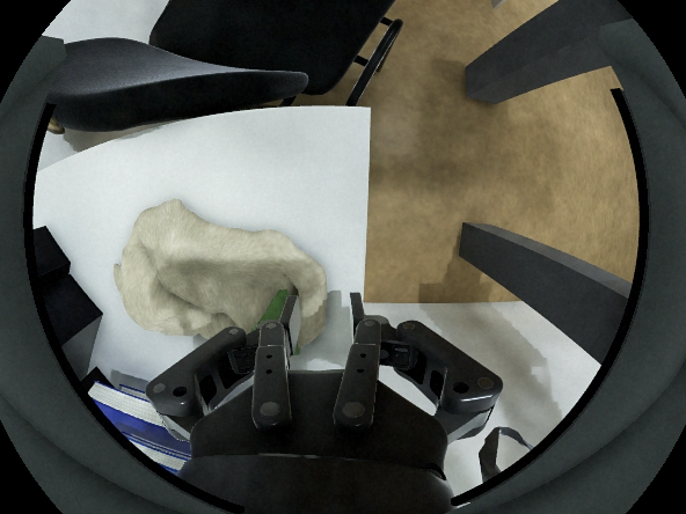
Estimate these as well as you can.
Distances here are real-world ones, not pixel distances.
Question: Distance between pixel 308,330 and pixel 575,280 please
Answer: Best guess: 51.4 cm.

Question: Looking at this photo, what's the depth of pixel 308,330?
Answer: 19.0 cm, roughly.

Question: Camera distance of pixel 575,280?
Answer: Approximately 36.8 cm.

